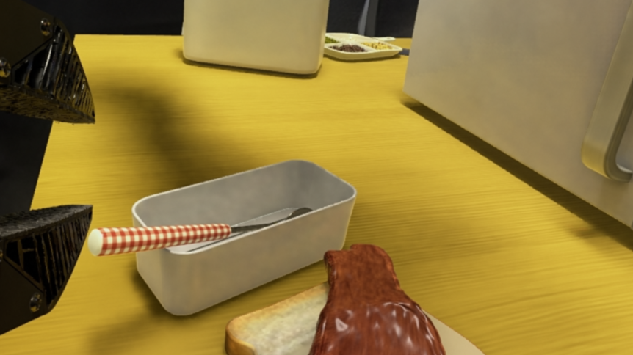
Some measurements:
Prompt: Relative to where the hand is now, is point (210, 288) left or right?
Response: right

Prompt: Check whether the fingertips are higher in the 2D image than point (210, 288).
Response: yes

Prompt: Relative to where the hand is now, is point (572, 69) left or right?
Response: right

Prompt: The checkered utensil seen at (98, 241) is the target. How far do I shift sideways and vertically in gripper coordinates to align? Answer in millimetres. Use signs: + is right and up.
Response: (-13, -37)

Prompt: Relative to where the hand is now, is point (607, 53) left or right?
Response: right

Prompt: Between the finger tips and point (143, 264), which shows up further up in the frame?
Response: the finger tips

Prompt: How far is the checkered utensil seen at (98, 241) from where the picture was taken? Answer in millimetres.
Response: 241

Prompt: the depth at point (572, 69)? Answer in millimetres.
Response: 432

